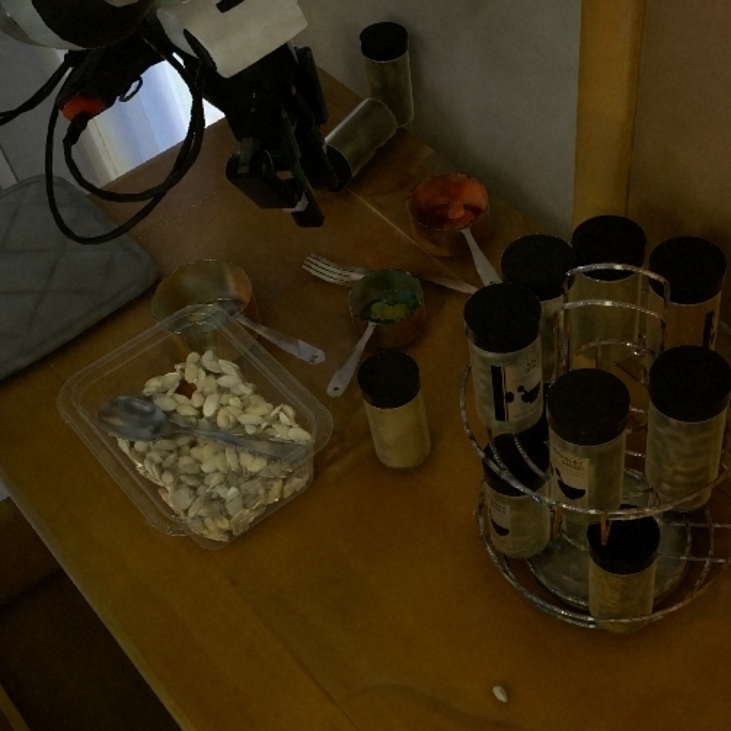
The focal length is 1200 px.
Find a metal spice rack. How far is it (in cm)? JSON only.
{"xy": [571, 575], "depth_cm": 82.7}
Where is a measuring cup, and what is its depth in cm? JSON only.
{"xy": [376, 281], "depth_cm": 100.4}
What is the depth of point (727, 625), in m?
0.809
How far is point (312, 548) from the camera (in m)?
0.874
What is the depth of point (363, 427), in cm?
93.8
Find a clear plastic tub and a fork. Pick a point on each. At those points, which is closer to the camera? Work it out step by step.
Clear plastic tub: pixel (227, 335), depth ~ 92.6 cm
Fork: pixel (354, 278), depth ~ 103.5 cm
Comparison: 92.6 < 103.5
Closer to the camera: clear plastic tub
